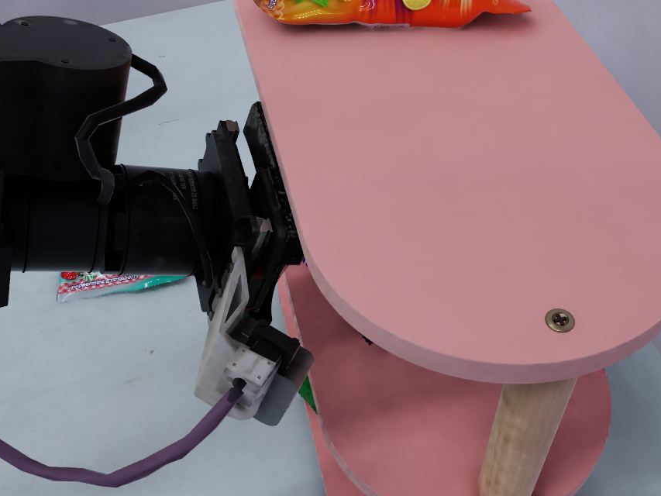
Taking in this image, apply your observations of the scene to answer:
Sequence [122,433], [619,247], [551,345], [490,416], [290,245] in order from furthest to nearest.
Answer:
[122,433] → [490,416] → [290,245] → [619,247] → [551,345]

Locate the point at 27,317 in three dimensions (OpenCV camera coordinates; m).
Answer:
(-0.307, 0.070, 0.775)

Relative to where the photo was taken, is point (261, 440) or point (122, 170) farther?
point (261, 440)

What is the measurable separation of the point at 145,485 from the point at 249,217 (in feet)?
1.239

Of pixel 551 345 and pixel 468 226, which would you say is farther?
pixel 468 226

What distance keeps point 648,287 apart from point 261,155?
203 mm

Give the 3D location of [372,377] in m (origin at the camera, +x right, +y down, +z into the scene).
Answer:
(0.027, 0.082, 0.490)

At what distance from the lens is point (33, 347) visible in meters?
0.751

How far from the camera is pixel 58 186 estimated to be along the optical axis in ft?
1.188

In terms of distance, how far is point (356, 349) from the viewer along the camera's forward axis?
50.4cm

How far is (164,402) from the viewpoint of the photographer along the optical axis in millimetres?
706

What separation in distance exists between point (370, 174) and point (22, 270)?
0.176 meters

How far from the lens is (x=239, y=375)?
32.7 centimetres

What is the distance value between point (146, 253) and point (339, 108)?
0.124m

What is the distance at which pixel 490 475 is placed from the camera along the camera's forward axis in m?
0.408

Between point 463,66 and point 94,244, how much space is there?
0.707 feet

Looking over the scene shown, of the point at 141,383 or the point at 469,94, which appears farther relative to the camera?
the point at 141,383

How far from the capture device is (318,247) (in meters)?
0.340

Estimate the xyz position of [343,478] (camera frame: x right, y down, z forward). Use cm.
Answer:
(1.1, 18.6, 62.1)

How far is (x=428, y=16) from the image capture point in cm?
43.6

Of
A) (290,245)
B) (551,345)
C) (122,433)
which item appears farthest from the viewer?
(122,433)

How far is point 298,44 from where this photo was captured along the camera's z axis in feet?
1.440

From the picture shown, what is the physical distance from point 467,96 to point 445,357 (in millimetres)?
159
